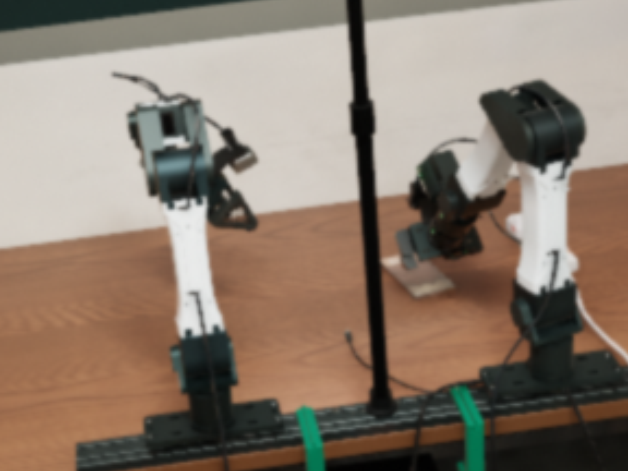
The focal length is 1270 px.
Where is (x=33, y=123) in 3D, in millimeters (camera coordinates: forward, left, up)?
(2407, 536, 215)

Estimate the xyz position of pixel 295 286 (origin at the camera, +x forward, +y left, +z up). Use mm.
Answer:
(2270, 34, -92)

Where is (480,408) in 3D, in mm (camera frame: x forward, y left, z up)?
(1862, -242, -253)

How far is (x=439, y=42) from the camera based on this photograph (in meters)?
2.468

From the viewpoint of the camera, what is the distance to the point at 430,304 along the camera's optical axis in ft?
7.160

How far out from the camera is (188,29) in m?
2.466

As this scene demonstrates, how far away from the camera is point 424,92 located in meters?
2.505

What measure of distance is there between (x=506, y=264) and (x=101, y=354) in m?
0.737

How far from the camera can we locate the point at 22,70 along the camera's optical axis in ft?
7.763

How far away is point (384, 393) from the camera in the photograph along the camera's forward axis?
184.4cm

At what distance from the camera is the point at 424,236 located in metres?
2.109

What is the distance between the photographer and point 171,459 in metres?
1.813

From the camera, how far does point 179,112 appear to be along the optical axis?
5.773ft

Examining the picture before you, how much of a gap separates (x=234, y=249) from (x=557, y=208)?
813 mm
